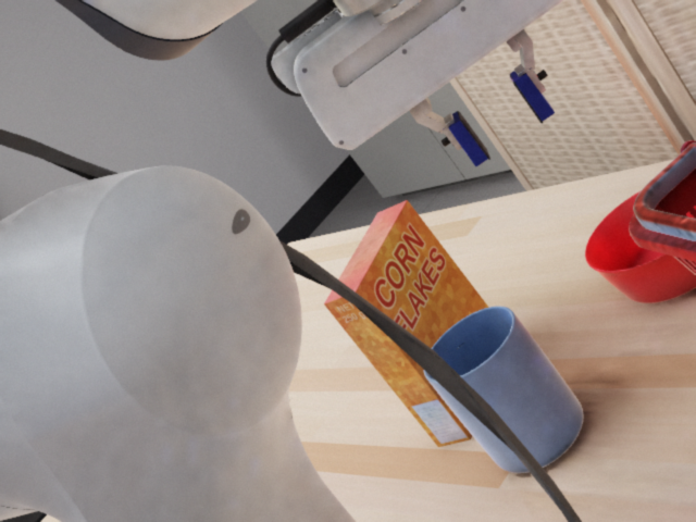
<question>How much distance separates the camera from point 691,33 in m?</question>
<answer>Roughly 1.03 metres.</answer>
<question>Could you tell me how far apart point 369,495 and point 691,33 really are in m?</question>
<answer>Roughly 0.53 metres.</answer>
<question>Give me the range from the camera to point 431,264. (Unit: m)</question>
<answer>Roughly 0.90 metres.</answer>
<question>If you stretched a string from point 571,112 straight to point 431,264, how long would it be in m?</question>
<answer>Roughly 0.45 metres.</answer>
